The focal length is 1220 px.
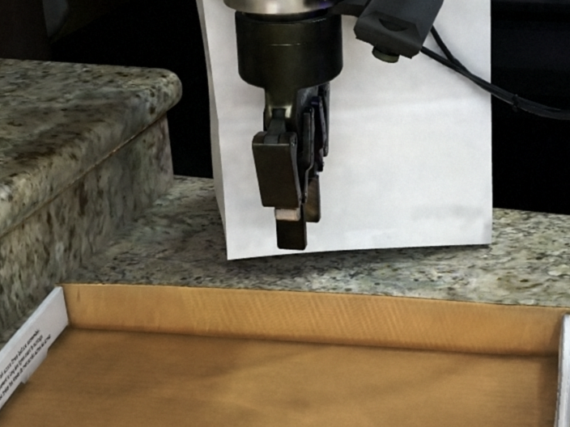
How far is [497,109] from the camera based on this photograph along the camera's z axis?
1936mm

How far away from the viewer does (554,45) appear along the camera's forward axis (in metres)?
1.939

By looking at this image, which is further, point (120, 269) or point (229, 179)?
point (120, 269)

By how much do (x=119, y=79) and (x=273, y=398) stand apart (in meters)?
0.452

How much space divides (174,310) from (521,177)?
1.471m

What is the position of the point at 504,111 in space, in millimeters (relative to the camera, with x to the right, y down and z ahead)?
(346, -162, 1933)

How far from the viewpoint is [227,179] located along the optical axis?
1017mm

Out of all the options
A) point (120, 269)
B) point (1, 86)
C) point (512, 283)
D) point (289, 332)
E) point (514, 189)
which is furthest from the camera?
point (514, 189)

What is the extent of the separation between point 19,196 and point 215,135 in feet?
0.742

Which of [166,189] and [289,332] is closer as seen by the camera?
[289,332]

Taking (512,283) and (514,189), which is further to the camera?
(514,189)

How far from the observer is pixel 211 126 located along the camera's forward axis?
1.145 metres

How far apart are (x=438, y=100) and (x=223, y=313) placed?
0.251 metres

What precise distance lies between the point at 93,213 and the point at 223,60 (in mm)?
220

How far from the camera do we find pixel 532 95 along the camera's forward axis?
1.902 metres

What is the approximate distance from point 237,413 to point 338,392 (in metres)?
0.074

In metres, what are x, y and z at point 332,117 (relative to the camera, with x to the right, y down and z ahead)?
(0.039, -0.079, 1.003)

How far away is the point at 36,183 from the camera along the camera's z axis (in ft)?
3.279

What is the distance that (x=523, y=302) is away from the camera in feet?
3.229

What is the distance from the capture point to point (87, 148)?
42.03 inches

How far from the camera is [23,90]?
1197 millimetres

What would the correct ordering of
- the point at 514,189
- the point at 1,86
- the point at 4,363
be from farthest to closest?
1. the point at 514,189
2. the point at 1,86
3. the point at 4,363

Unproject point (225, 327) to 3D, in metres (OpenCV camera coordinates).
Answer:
(-0.047, 0.089, 0.957)
